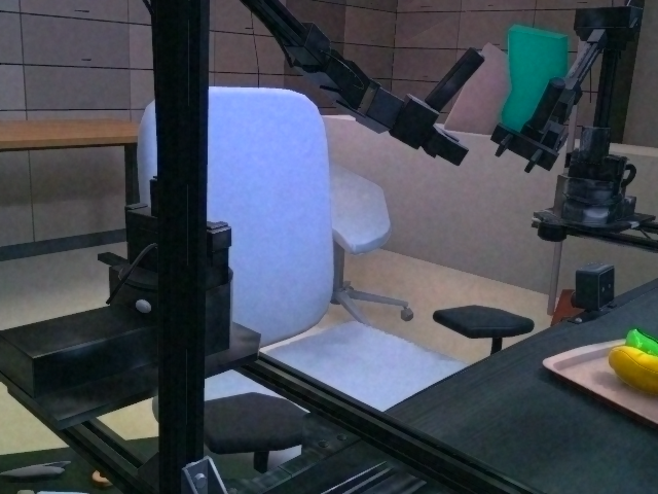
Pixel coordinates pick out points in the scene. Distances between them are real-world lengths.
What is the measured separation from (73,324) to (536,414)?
1.334 ft

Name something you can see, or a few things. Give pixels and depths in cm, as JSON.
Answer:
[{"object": "banana", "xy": [641, 373], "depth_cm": 62.9}]

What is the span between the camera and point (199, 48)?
0.350m

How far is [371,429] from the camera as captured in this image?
1.735 feet

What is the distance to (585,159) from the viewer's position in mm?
1263

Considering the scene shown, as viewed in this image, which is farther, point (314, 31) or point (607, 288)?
point (607, 288)

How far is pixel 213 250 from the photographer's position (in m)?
0.571

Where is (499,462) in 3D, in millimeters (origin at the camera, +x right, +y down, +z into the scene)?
(129, 164, 516)

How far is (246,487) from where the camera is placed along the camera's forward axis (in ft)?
1.531

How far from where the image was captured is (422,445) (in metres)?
0.499

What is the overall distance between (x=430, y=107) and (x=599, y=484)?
1.492 ft

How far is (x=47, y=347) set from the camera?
531mm

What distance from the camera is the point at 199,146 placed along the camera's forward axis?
0.364m

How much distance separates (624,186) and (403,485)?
96.2 cm

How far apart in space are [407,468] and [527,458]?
97 millimetres

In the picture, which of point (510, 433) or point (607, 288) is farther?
point (607, 288)

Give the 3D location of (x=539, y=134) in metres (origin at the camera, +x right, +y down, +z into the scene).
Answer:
(0.307, -0.164, 0.990)

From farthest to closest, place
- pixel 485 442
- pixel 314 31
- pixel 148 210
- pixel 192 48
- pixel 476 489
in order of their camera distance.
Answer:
pixel 314 31 → pixel 148 210 → pixel 485 442 → pixel 476 489 → pixel 192 48
